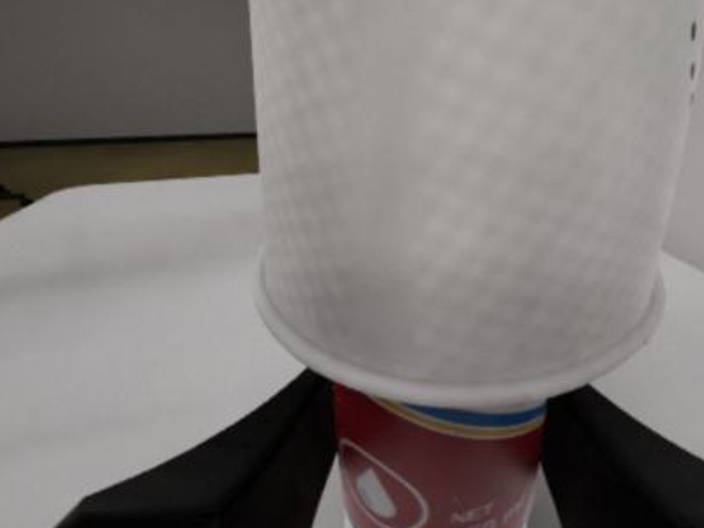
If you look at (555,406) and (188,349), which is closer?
(555,406)

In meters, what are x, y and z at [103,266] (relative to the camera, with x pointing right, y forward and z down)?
(-0.183, 0.341, -0.005)

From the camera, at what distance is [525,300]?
38 mm

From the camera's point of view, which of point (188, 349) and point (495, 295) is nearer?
point (495, 295)

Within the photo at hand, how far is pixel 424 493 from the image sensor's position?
7.9 cm

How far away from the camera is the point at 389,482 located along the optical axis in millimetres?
83

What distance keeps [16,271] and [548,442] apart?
0.394 m

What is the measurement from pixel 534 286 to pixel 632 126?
0.067ft

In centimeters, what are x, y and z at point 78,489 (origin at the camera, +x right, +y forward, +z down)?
(-9.6, 18.1, 8.2)

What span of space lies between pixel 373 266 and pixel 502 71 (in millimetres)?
25

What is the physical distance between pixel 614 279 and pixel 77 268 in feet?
1.261

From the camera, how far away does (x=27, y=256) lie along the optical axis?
371 mm

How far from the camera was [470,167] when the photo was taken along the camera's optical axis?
3.3cm

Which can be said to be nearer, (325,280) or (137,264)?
(325,280)

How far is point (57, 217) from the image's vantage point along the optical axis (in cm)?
44.8

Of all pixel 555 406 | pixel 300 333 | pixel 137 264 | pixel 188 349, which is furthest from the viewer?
pixel 137 264

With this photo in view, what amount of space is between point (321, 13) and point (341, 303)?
3.3 cm

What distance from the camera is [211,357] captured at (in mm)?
232

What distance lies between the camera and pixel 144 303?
287 millimetres

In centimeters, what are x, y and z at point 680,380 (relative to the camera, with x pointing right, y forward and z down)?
(17.6, 16.0, 6.3)

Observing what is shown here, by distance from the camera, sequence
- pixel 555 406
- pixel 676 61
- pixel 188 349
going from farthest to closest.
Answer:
pixel 188 349, pixel 555 406, pixel 676 61

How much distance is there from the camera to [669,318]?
196 millimetres
